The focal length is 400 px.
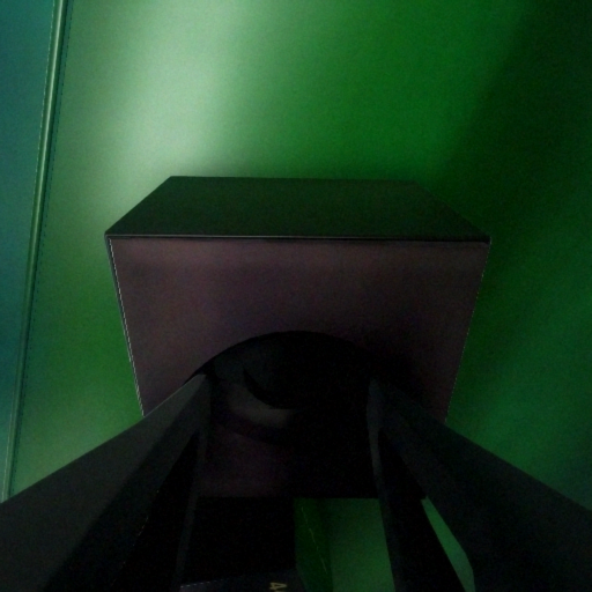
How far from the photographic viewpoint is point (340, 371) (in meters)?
0.124

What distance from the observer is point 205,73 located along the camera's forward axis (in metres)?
0.135

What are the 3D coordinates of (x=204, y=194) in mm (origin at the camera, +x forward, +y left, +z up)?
(125, 29, 32)

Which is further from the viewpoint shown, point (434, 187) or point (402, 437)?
point (434, 187)

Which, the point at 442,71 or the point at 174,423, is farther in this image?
the point at 442,71

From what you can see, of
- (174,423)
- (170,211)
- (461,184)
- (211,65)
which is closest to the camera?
(174,423)

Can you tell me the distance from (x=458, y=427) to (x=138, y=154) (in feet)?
0.671

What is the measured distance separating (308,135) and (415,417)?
106 millimetres

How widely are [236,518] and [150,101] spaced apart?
0.577 ft

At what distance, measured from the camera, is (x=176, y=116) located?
141mm

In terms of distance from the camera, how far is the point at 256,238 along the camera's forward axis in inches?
3.74

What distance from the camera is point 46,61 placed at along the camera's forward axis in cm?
13.1

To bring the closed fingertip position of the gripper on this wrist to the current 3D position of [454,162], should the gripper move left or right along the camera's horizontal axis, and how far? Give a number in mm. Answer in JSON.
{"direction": "right", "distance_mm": 62}

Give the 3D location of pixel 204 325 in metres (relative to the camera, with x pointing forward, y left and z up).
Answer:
(0.104, 0.024, -0.008)

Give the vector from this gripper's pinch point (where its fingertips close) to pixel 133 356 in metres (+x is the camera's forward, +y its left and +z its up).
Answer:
(-0.008, 0.042, 0.011)

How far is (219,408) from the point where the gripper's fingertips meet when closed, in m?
0.024

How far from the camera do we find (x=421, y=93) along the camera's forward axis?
14.0 cm

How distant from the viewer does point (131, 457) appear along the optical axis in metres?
0.066

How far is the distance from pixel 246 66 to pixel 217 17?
0.016 meters

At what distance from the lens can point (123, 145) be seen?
145 mm

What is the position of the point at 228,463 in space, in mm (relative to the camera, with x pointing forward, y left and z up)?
(126, 21, -53)

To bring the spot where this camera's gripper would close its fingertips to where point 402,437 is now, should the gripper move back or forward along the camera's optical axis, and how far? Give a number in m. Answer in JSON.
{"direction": "back", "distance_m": 0.031}

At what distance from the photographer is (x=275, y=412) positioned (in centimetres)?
13.1

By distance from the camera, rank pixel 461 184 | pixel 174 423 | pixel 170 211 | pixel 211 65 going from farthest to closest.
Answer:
1. pixel 461 184
2. pixel 211 65
3. pixel 170 211
4. pixel 174 423

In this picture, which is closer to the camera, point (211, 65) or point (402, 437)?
point (402, 437)

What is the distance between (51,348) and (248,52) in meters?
0.153

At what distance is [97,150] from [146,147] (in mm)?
18
